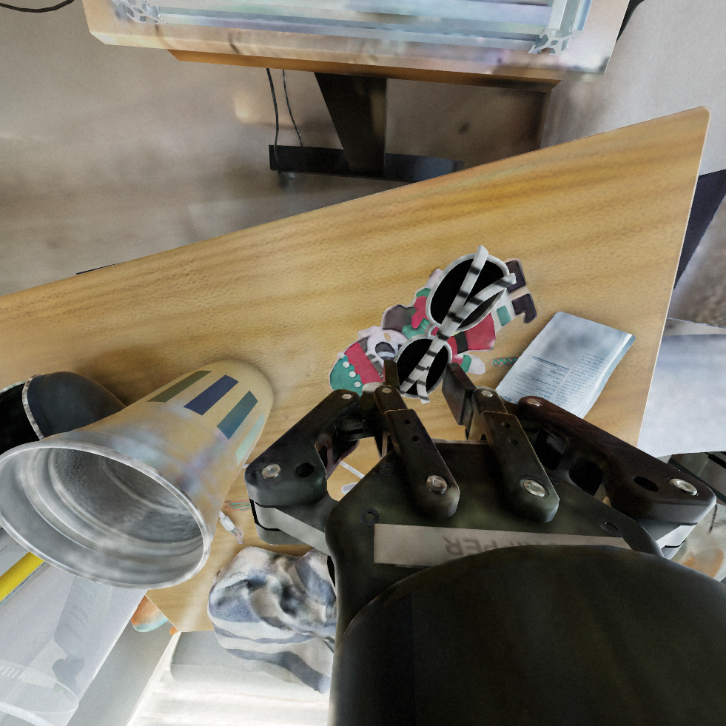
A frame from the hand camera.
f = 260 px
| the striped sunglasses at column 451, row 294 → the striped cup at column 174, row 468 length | 150 mm |
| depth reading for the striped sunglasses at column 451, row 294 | 134 mm |
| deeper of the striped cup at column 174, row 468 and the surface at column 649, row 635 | The striped cup at column 174, row 468 |
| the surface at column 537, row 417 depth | 109 mm |
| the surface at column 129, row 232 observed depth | 1072 mm |
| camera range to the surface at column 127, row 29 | 318 mm |
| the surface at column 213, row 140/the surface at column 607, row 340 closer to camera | The surface at column 607, row 340 |
